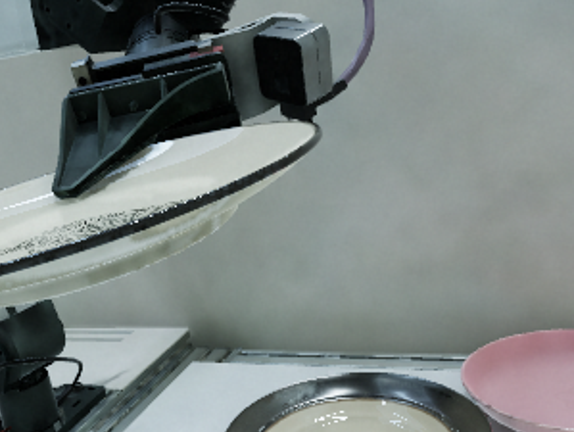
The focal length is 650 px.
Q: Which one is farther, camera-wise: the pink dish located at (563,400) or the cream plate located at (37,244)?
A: the pink dish
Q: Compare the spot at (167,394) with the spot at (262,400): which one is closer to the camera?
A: the spot at (262,400)
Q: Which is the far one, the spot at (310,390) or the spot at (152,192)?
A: the spot at (310,390)
